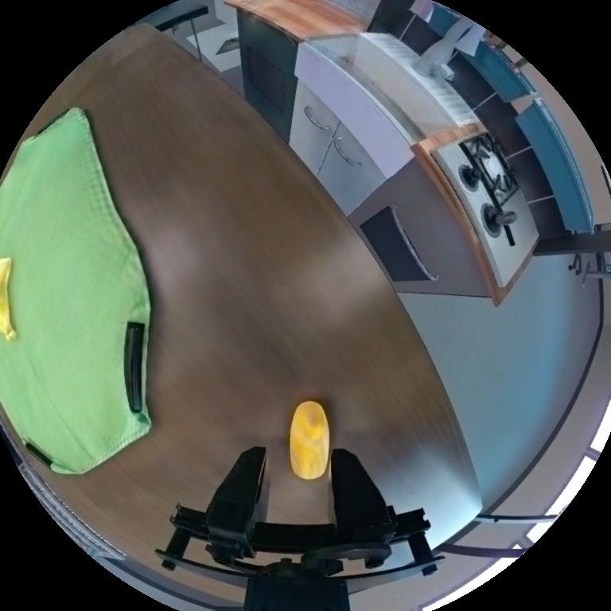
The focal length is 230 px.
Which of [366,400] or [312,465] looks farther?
[366,400]

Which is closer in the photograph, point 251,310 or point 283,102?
point 251,310

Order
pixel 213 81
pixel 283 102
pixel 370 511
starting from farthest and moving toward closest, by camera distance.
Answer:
1. pixel 283 102
2. pixel 213 81
3. pixel 370 511

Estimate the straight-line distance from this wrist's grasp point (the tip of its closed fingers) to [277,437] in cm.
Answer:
1.9

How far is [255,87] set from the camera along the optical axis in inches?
20.16

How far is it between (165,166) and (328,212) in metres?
0.088

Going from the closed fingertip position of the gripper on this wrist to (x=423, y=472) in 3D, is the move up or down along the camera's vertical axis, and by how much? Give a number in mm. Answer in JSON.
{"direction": "down", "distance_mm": 46}

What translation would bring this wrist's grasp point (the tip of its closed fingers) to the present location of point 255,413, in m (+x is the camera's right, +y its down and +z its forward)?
(-0.022, -0.027, 0.008)

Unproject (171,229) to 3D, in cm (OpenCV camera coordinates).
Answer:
(-6.3, -3.6, 9.0)

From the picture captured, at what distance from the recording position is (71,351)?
0.082 m

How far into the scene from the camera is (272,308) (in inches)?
3.93

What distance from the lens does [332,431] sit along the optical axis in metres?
0.109

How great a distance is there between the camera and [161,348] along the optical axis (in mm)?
94

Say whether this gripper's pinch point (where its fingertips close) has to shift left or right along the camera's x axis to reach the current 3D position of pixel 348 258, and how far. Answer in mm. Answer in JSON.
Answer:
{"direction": "right", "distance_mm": 22}

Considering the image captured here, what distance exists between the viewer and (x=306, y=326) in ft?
0.337

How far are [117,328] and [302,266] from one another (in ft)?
0.322

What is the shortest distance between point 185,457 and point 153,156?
0.170 meters

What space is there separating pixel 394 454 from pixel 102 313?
189 millimetres

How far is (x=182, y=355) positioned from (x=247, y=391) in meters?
0.036

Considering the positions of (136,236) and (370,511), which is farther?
(136,236)

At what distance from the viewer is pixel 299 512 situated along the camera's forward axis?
0.112 meters

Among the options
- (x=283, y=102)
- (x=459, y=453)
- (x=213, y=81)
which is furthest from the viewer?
(x=283, y=102)

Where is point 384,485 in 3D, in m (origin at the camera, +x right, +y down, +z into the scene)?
(0.056, 0.128, 0.119)

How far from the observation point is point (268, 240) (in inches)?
3.83

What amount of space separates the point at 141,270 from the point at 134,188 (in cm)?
4.7

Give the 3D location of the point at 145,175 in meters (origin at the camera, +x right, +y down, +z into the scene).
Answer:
(-0.084, -0.068, 0.085)

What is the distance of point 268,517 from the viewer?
0.360 feet
